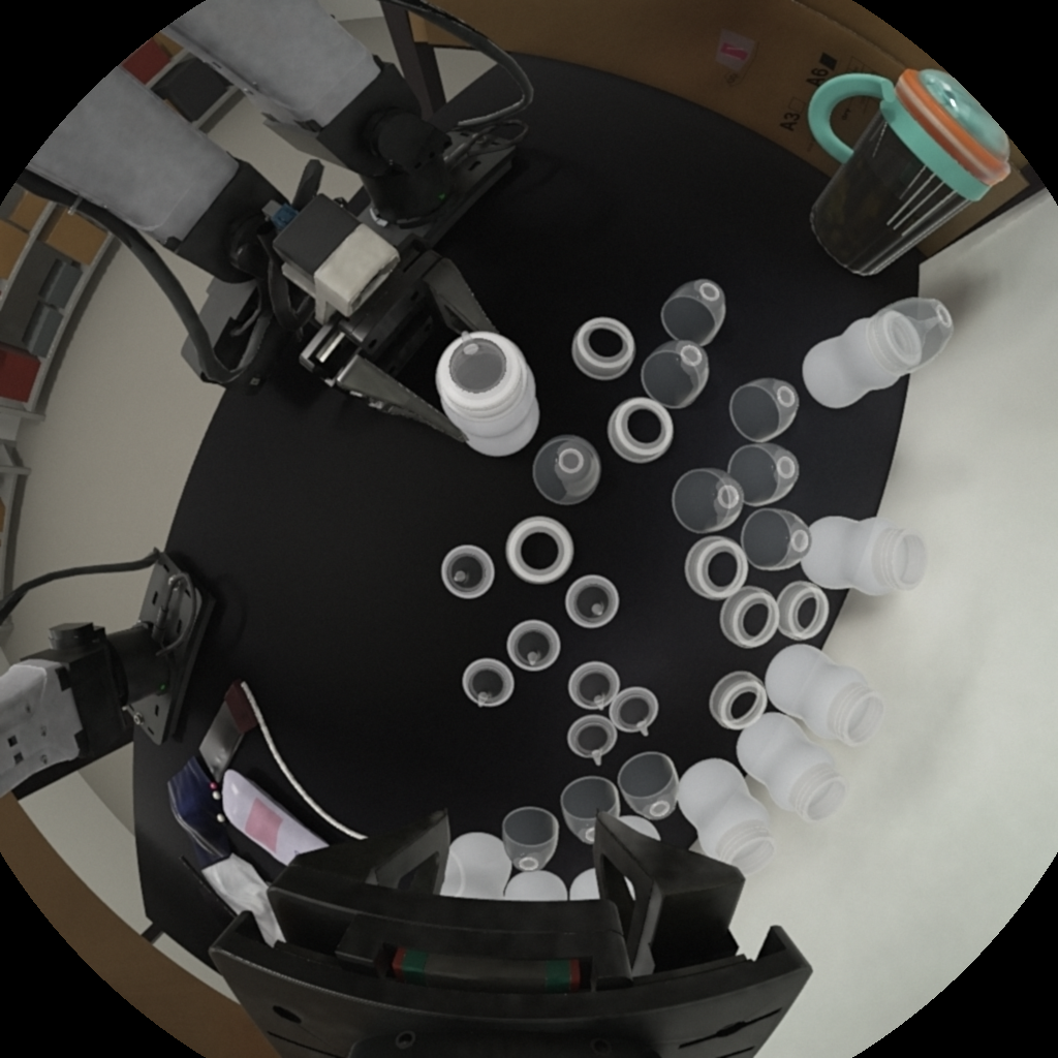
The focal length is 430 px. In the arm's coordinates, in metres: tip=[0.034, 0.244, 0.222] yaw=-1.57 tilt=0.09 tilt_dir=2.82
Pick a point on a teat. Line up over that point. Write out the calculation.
Teat: at (594, 728)
Where the gripper would land: (531, 681)
Offset right in the picture ≈ 0.044 m
Offset up in the picture ≈ -0.032 m
Picture right, in the arm's axes = (cos(yaw), sin(yaw)) = (cos(-1.57), sin(-1.57)) = (0.001, -1.000)
Picture up, in the arm's axes = (-sin(yaw), cos(yaw)) = (1.000, 0.001)
Move = offset right × picture right + offset up × picture up = 0.044 × (0.001, -1.000) + (-0.032) × (1.000, 0.001) = (-0.032, -0.044) m
Target = tip + move = (0.034, 0.244) + (-0.032, -0.044) = (0.002, 0.200) m
Length of the move = √((-0.032)² + (-0.044)²) = 0.054 m
Lined up already (within 0.02 m)? 0.054 ≥ 0.02, so no
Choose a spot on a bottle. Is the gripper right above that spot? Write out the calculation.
Bottle: at (767, 747)
Where the gripper would land: (531, 681)
Offset right in the picture ≈ 0.166 m
Offset up in the picture ≈ -0.045 m
Picture right, in the arm's axes = (cos(yaw), sin(yaw)) = (cos(-1.57), sin(-1.57)) = (0.001, -1.000)
Picture up, in the arm's axes = (-sin(yaw), cos(yaw)) = (1.000, 0.001)
Move = offset right × picture right + offset up × picture up = 0.166 × (0.001, -1.000) + (-0.045) × (1.000, 0.001) = (-0.045, -0.166) m
Target = tip + move = (0.034, 0.244) + (-0.045, -0.166) = (-0.011, 0.078) m
Length of the move = √((-0.045)² + (-0.166)²) = 0.172 m
Lined up (within 0.02 m)? 0.172 ≥ 0.02, so no
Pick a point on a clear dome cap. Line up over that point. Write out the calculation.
Clear dome cap: at (527, 834)
Where the gripper would land: (531, 681)
Offset right in the picture ≈ -0.002 m
Offset up in the picture ≈ -0.116 m
Picture right, in the arm's axes = (cos(yaw), sin(yaw)) = (cos(-1.57), sin(-1.57)) = (0.001, -1.000)
Picture up, in the arm's axes = (-sin(yaw), cos(yaw)) = (1.000, 0.001)
Move = offset right × picture right + offset up × picture up = -0.002 × (0.001, -1.000) + (-0.116) × (1.000, 0.001) = (-0.116, 0.002) m
Target = tip + move = (0.034, 0.244) + (-0.116, 0.002) = (-0.082, 0.246) m
Length of the move = √((-0.116)² + 0.002²) = 0.116 m
Lined up already (within 0.02 m)? 0.116 ≥ 0.02, so no
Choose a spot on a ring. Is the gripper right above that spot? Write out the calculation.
Ring: at (730, 689)
Where the gripper would land: (531, 681)
Offset right in the picture ≈ 0.142 m
Offset up in the picture ≈ -0.006 m
Picture right, in the arm's axes = (cos(yaw), sin(yaw)) = (cos(-1.57), sin(-1.57)) = (0.001, -1.000)
Picture up, in the arm's axes = (-sin(yaw), cos(yaw)) = (1.000, 0.001)
Move = offset right × picture right + offset up × picture up = 0.142 × (0.001, -1.000) + (-0.006) × (1.000, 0.001) = (-0.006, -0.142) m
Target = tip + move = (0.034, 0.244) + (-0.006, -0.142) = (0.028, 0.102) m
Length of the move = √((-0.006)² + (-0.142)²) = 0.142 m
Lined up (within 0.02 m)? 0.142 ≥ 0.02, so no
